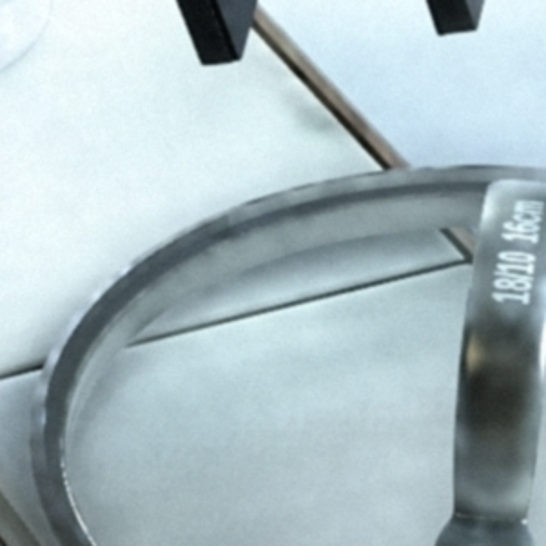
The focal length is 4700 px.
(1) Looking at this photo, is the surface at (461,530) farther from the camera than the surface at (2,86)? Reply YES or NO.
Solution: NO
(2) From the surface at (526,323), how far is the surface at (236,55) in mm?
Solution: 72 millimetres
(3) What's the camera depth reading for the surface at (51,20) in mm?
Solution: 969 millimetres
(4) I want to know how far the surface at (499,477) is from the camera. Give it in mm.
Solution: 795 millimetres
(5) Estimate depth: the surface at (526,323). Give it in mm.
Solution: 797 millimetres
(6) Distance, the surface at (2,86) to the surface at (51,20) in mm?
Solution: 28 millimetres
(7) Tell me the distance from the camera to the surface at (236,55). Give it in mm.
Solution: 769 millimetres
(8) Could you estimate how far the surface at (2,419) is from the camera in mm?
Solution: 853 millimetres
